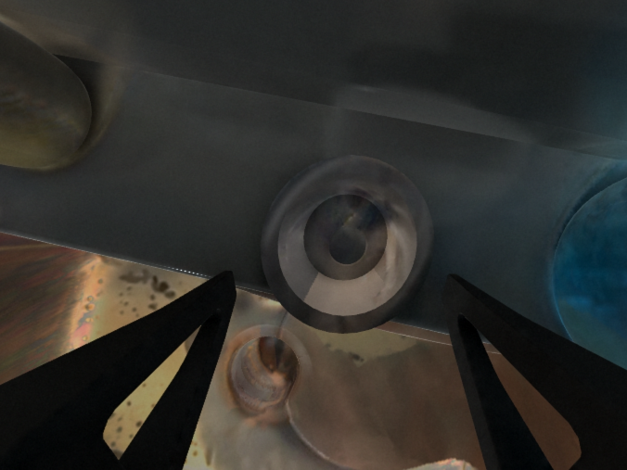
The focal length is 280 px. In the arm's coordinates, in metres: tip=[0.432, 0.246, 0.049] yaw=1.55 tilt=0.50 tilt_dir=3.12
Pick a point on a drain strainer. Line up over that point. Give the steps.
Drain strainer: at (346, 273)
Spot straight below the gripper: (338, 275)
Error right in the picture ≈ 0.004 m
Error up in the picture ≈ 0.001 m
Picture right, in the arm's axes = (cos(yaw), sin(yaw)) = (cos(1.55), sin(1.55)) = (0.021, 1.000)
Picture up, in the arm's axes = (-sin(yaw), cos(yaw)) = (-1.000, 0.021)
Move = error right × picture right + error up × picture up = 0.004 × (0.021, 1.000) + 0.001 × (-1.000, 0.021) = (-0.001, 0.004) m
New position = tip + move = (0.432, 0.246) + (-0.001, 0.004) = (0.431, 0.250) m
Distance to move = √((-0.001)² + 0.004²) = 0.004 m
Lined up already (within 0.02 m)? 0.004 < 0.02, so yes
